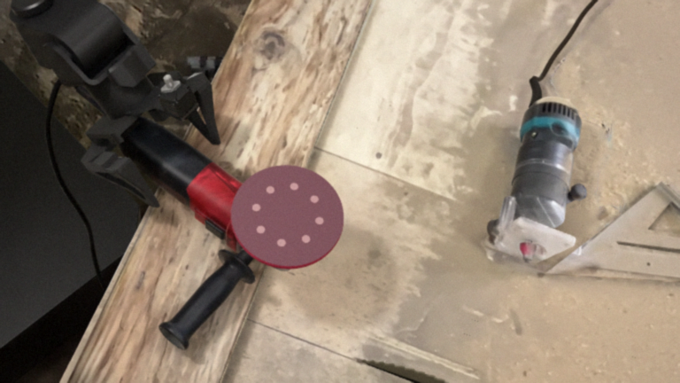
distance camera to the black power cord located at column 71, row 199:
1158 mm
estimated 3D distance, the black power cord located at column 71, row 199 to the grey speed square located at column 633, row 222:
721 mm
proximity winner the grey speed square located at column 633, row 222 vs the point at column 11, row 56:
The grey speed square located at column 633, row 222
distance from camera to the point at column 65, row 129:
1787 mm
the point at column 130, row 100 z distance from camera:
883 mm
